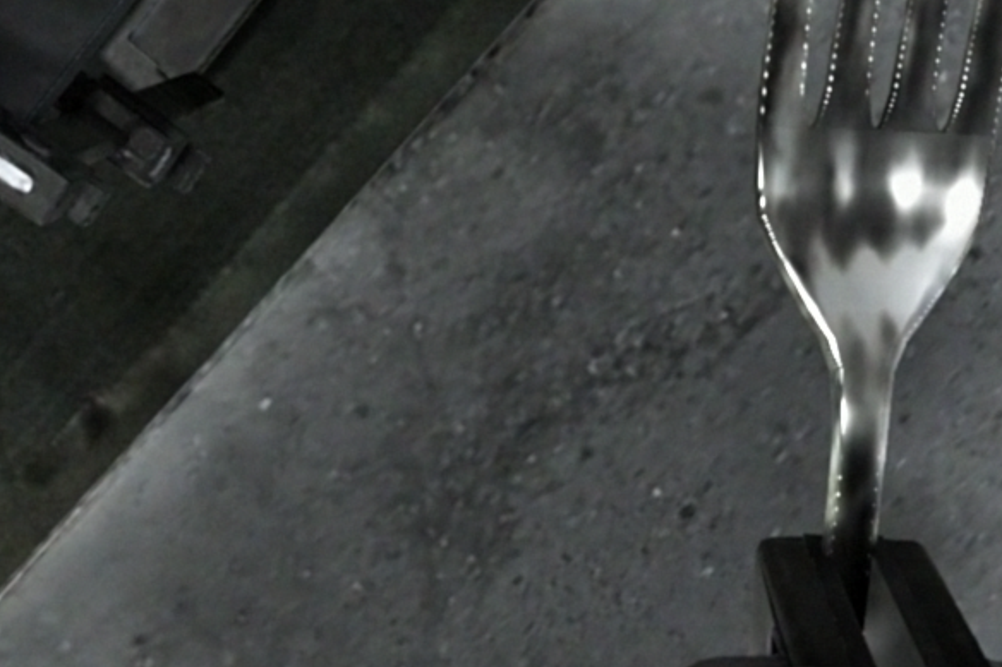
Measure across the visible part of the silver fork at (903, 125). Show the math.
Actual span ≈ 2.6 cm
Opposite edges: (758, 99), (995, 142)
Span in pixels = √((995 − 758)² + (142 − 99)²) = 241 px
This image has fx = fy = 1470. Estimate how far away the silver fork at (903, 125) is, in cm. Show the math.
Distance = focal length × actual span / span in pixels = 1470 × 2.6 / 241 = 15.9 cm
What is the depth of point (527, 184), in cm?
38.8
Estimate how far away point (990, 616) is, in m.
0.44
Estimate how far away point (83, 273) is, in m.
1.36
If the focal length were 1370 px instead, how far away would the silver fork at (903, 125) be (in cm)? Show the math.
Distance = focal length × actual span / span in pixels = 1370 × 2.6 / 241 = 14.8 cm
